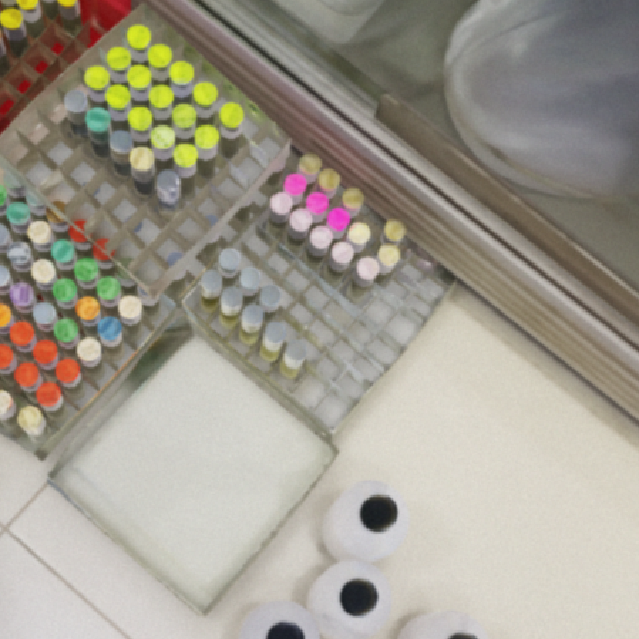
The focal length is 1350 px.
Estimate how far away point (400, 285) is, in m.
1.042
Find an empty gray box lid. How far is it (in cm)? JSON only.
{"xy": [175, 421], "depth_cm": 98.8}
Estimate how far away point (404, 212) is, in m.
0.957
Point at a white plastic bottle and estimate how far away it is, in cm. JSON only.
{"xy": [363, 605], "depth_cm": 83.5}
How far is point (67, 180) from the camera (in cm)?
93.2
